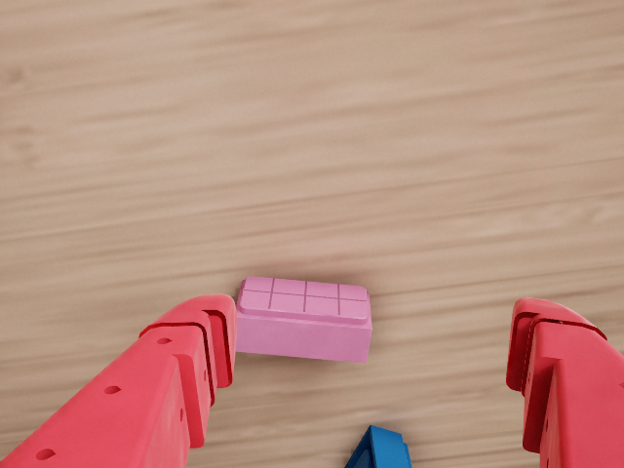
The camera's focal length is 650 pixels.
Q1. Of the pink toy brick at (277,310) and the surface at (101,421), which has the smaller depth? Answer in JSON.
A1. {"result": "surface at (101,421)"}

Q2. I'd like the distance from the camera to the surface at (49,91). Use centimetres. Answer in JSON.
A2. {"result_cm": 13.7}

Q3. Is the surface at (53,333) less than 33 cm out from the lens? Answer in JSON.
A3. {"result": true}

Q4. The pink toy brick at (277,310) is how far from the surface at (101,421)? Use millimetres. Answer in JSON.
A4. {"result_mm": 83}

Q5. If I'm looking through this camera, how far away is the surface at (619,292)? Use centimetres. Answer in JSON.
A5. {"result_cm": 16.1}

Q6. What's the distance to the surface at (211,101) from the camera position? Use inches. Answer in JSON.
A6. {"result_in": 5.4}

